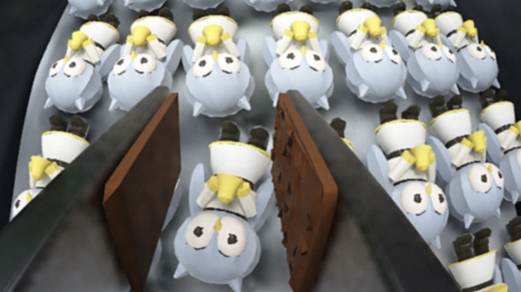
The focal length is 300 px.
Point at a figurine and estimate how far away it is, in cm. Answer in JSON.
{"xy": [226, 252], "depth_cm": 8.3}
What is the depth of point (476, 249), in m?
0.086
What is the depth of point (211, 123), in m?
0.135
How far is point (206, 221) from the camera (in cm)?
8.9
